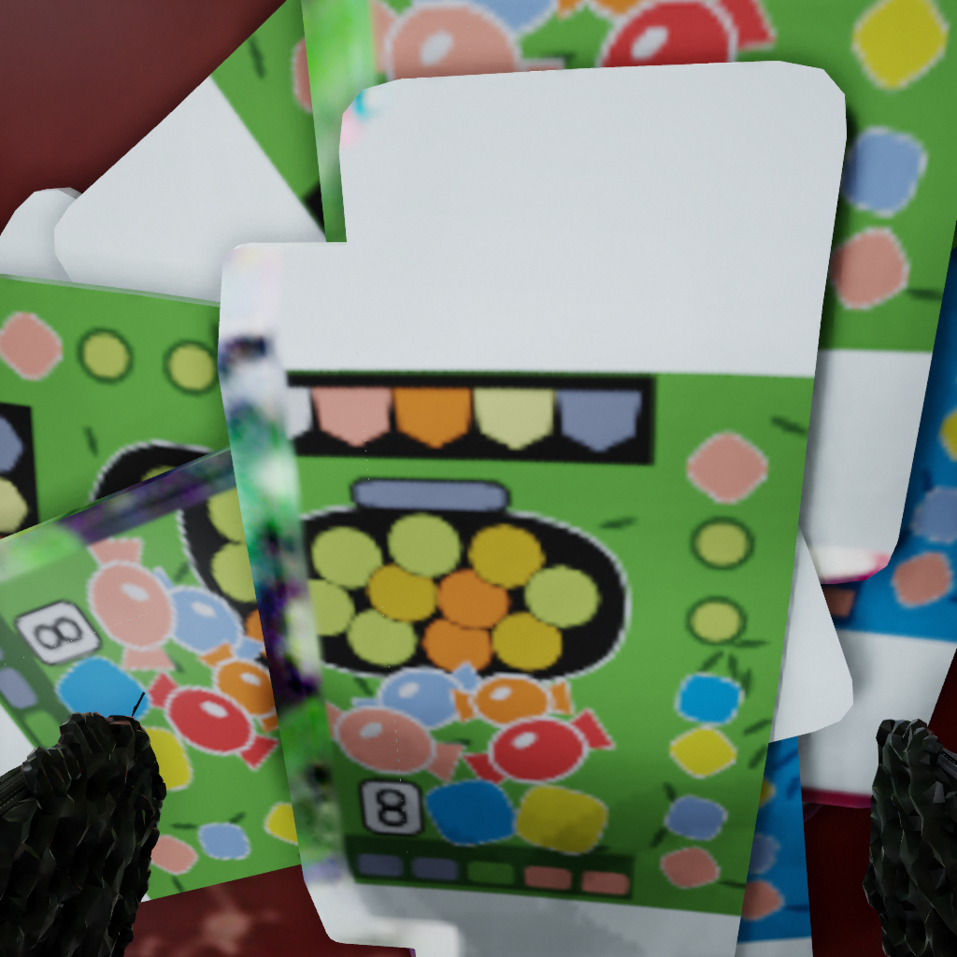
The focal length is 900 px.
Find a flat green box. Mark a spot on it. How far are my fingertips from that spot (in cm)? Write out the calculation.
Where the fingertips would meet: pixel (504, 767), depth ≈ 9.7 cm
Flat green box: pixel (554, 335), depth ≈ 8.7 cm
Ahead = object depth - fingertip depth = 8.7 - 9.7 = -1.0 cm
Right of the fingertips ≈ 0.5 cm
Down from the fingertips ≈ -4.5 cm
Distance = sqrt(ahead^2 + right^2 + down^2) = sqrt((-1.0)^2 + 0.5^2 + (-4.5)^2) = 4.6 cm
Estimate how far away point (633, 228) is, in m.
0.08
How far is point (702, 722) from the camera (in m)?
0.11
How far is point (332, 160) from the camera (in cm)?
8.7
